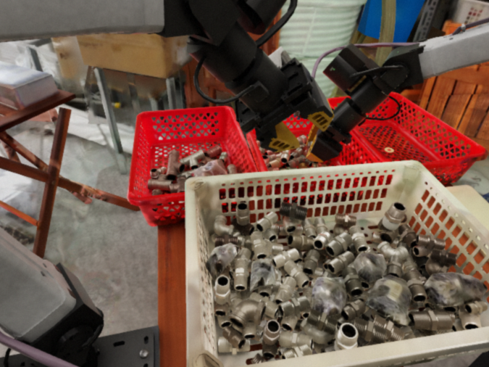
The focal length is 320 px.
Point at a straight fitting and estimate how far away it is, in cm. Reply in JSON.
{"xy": [272, 329], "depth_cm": 40.7}
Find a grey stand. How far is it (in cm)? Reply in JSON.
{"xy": [102, 80], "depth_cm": 134.5}
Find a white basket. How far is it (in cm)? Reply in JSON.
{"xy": [204, 196], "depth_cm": 56.1}
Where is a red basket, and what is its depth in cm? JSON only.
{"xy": [223, 114], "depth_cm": 85.6}
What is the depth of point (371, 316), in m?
0.490
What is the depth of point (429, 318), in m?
0.422
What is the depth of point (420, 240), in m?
0.525
